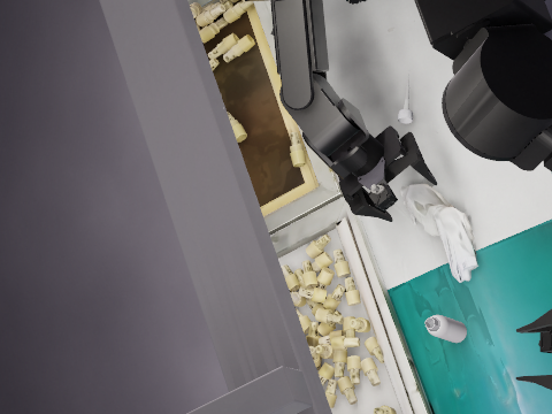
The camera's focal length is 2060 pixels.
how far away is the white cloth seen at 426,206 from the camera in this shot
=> 2.94 meters
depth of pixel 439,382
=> 2.89 meters
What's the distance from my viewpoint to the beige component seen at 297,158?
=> 3.05 meters
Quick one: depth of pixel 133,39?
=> 2.27 meters
